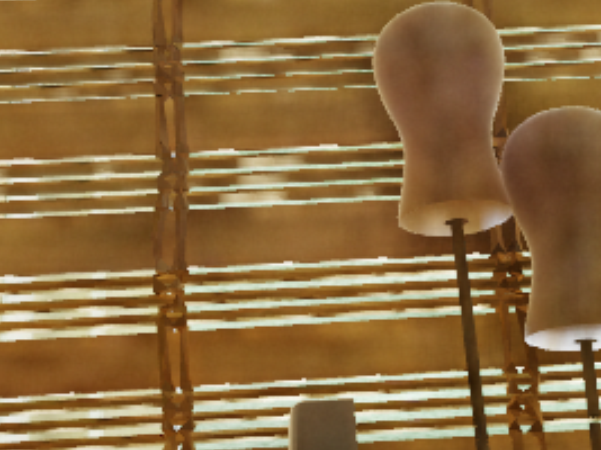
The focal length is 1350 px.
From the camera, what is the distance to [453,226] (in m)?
0.185

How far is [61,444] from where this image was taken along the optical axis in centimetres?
19.1

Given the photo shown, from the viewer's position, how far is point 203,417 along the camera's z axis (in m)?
0.192

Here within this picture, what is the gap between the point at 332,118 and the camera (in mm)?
207

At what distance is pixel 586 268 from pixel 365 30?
60 millimetres

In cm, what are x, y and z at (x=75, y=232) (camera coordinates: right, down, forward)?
(-3.3, 0.1, 20.2)

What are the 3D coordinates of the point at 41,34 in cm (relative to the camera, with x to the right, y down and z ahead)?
(-4.1, -3.0, 21.3)

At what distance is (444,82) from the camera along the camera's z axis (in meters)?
0.184

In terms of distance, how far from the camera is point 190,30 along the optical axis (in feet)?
0.699

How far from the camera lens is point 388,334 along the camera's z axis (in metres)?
0.196

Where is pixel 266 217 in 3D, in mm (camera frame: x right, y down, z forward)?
(-5, -1, 202)

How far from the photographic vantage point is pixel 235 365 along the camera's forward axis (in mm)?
195

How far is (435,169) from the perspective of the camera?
0.182 metres
